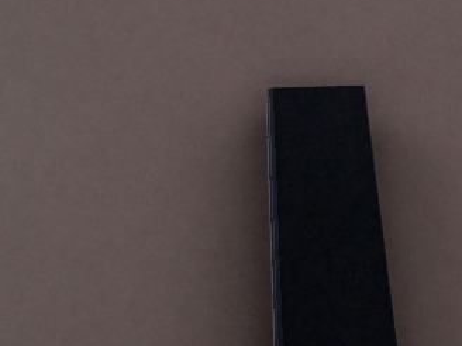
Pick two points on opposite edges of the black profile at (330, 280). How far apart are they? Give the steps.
True size ~ 3.9 cm
Opposite edges: (271, 282), (388, 279)
Size in pixels = sqrt((388 - 271)**2 + (282 - 279)**2) = 117 px
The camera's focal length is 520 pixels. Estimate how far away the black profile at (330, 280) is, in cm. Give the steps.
Depth = focal length * true size / size in pixels = 520 * 3.9 / 117 = 17.3 cm
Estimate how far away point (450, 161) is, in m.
0.21
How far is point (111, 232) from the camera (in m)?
0.21
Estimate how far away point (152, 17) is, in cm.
26.0
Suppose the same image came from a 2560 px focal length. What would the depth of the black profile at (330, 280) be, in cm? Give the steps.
Depth = focal length * true size / size in pixels = 2560 * 3.9 / 117 = 85.3 cm
